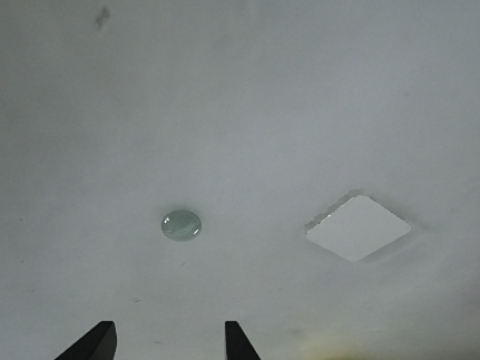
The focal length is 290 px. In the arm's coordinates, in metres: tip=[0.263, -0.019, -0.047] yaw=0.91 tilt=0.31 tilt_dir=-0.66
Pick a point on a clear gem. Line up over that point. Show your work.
Clear gem: pixel (178, 227)
Going straight down, the gripper lands at: (182, 224)
Offset right in the image ≈ -0.002 m
Offset up in the image ≈ -0.001 m
Image right, in the arm's axes = (cos(yaw), sin(yaw)) = (cos(0.91), sin(0.91)) = (0.614, 0.790)
Image up, in the arm's axes = (-sin(yaw), cos(yaw)) = (-0.790, 0.614)
Move = offset right × image right + offset up × image up = -0.002 × (0.614, 0.790) + (-0.001) × (-0.790, 0.614) = (0.000, -0.002) m
Goal = tip + move = (0.263, -0.019) + (0.000, -0.002) = (0.263, -0.021) m
Length of the move = √(0.000² + (-0.002)²) = 0.002 m
Lined up already (within 0.02 m)? 0.002 < 0.02, so yes
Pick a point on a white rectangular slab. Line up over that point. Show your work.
White rectangular slab: pixel (365, 230)
Going straight down, the gripper lands at: (182, 224)
Offset right in the image ≈ 0.085 m
Offset up in the image ≈ -0.010 m
Image right, in the arm's axes = (cos(yaw), sin(yaw)) = (cos(0.91), sin(0.91)) = (0.614, 0.790)
Image up, in the arm's axes = (-sin(yaw), cos(yaw)) = (-0.790, 0.614)
Move = offset right × image right + offset up × image up = 0.085 × (0.614, 0.790) + (-0.010) × (-0.790, 0.614) = (0.060, 0.061) m
Goal = tip + move = (0.263, -0.019) + (0.060, 0.061) = (0.323, 0.042) m
Length of the move = √(0.060² + 0.061²) = 0.086 m
Lined up already (within 0.02 m)? 0.086 ≥ 0.02, so no
